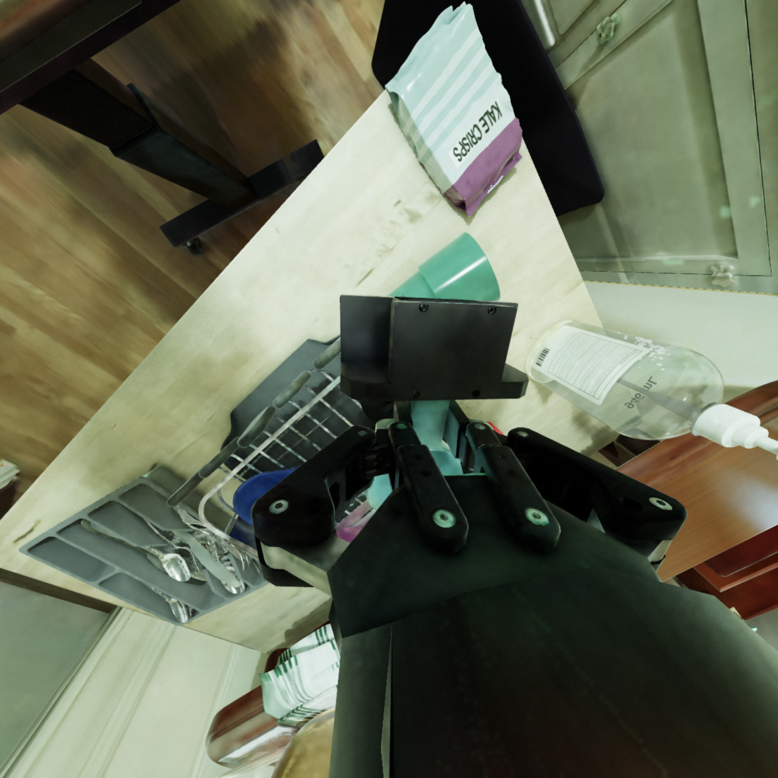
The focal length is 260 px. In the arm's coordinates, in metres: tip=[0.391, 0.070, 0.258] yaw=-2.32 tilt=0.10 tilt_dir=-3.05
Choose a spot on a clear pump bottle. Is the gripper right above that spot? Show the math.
Clear pump bottle: at (667, 395)
Where the gripper would land: (391, 343)
Offset right in the picture ≈ 0.235 m
Offset up in the picture ≈ -0.011 m
Picture right, in the arm's axes = (cos(yaw), sin(yaw)) = (cos(-2.32), sin(-2.32)) = (-0.681, -0.732)
Picture up, in the arm's axes = (-sin(yaw), cos(yaw)) = (0.732, -0.681)
Move = offset right * picture right + offset up * picture up = 0.235 * (-0.681, -0.732) + (-0.011) * (0.732, -0.681) = (-0.168, -0.165) m
Target = tip + move = (0.391, 0.070) + (-0.168, -0.165) = (0.223, -0.095) m
Length of the move = sqrt((-0.168)^2 + (-0.165)^2) = 0.235 m
Lined up (within 0.02 m)? 0.235 >= 0.02, so no
